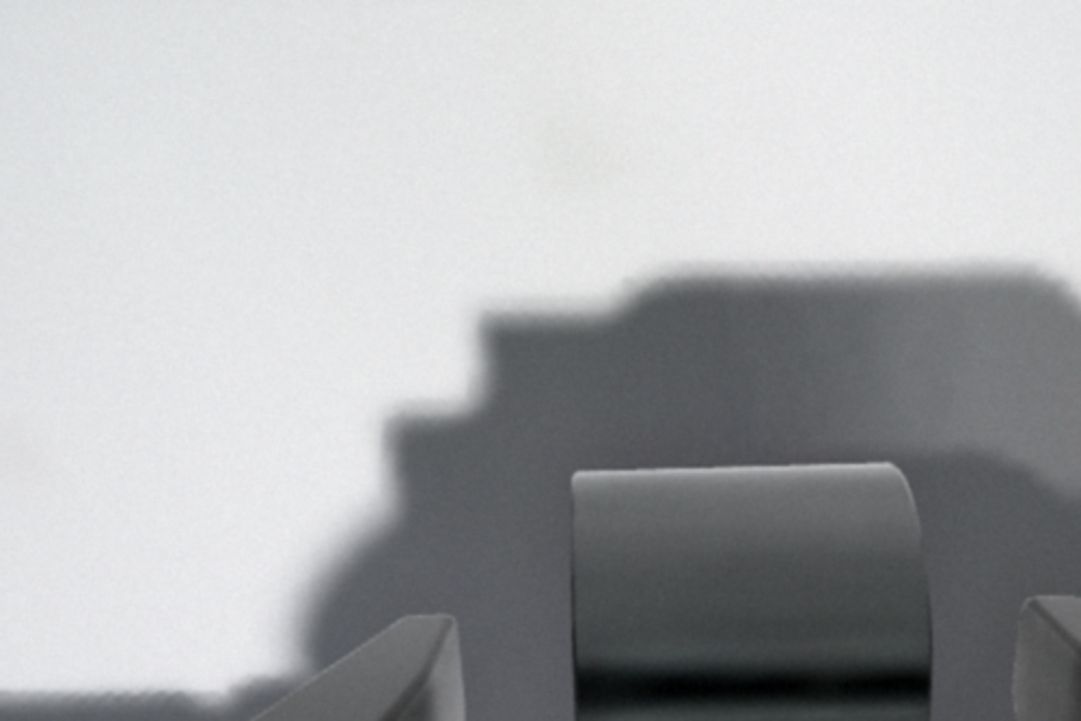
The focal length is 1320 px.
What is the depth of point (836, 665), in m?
0.103
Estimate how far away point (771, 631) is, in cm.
10.2
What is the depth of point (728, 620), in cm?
10.2
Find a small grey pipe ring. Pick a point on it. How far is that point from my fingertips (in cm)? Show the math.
Where the fingertips would meet: at (740, 664), depth ≈ 11.2 cm
Small grey pipe ring: at (792, 601), depth ≈ 10.3 cm
Forward = object depth - fingertip depth = 10.3 - 11.2 = -0.9 cm
Right of the fingertips ≈ 0.4 cm
Down from the fingertips ≈ -0.6 cm
Straight-line distance = sqrt(forward^2 + right^2 + down^2) = sqrt((-0.9)^2 + 0.4^2 + (-0.6)^2) = 1.2 cm
